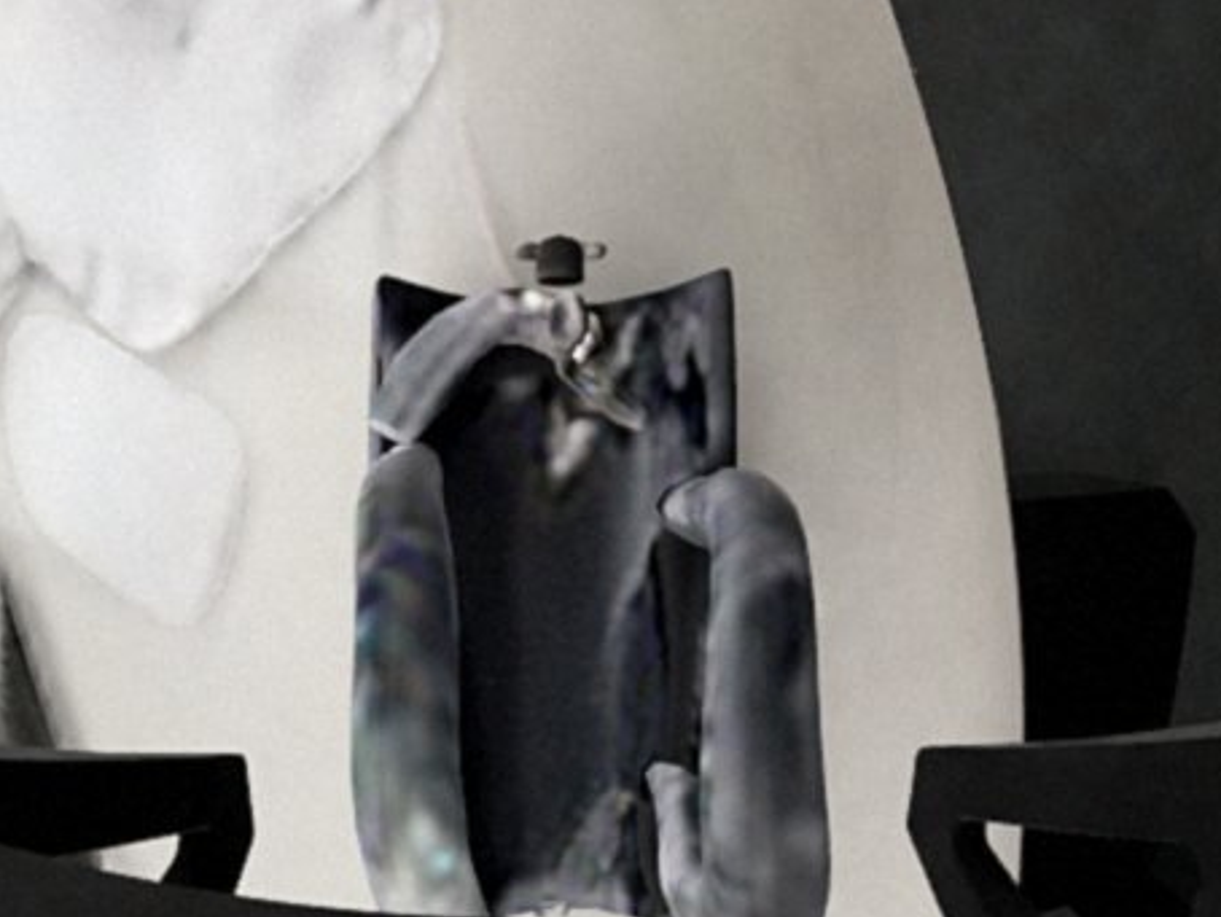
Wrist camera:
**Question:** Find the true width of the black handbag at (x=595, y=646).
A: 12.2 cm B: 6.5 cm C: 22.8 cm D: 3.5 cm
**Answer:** B: 6.5 cm

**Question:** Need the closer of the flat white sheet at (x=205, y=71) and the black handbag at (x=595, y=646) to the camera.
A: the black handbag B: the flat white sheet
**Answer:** A: the black handbag

